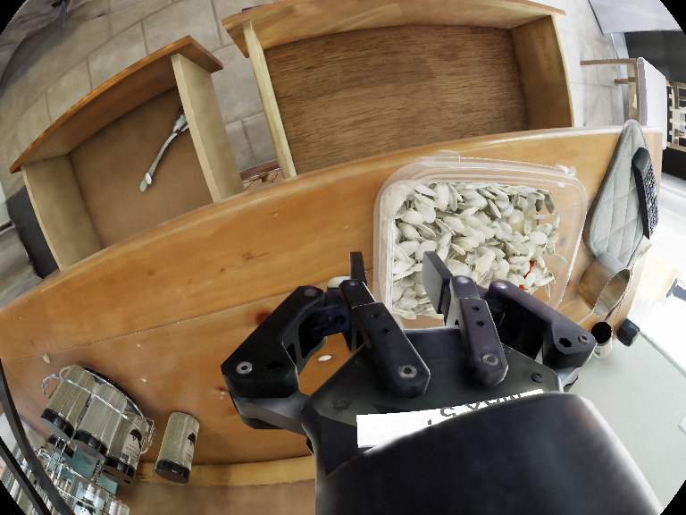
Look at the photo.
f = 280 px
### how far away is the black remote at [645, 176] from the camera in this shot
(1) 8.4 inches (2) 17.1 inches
1

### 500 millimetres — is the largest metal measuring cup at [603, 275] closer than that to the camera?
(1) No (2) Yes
2

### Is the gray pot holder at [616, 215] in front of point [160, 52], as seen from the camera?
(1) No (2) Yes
1

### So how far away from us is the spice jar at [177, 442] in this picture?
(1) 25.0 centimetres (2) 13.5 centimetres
1

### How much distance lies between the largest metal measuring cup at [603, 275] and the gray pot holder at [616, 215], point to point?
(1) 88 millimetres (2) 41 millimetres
1

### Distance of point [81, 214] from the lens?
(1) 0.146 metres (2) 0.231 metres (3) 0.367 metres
3

